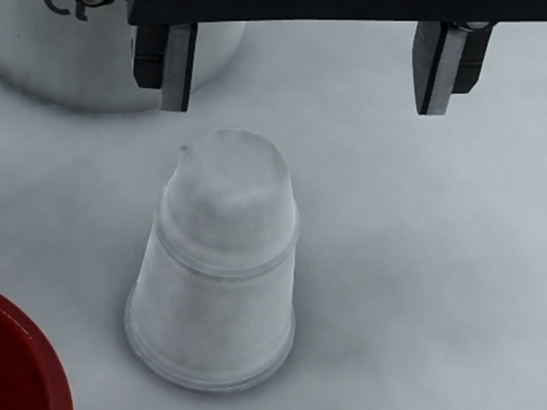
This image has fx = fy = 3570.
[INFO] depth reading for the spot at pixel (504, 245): 98 cm
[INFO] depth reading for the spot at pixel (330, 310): 96 cm
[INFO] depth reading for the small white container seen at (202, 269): 91 cm
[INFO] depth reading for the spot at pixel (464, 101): 101 cm
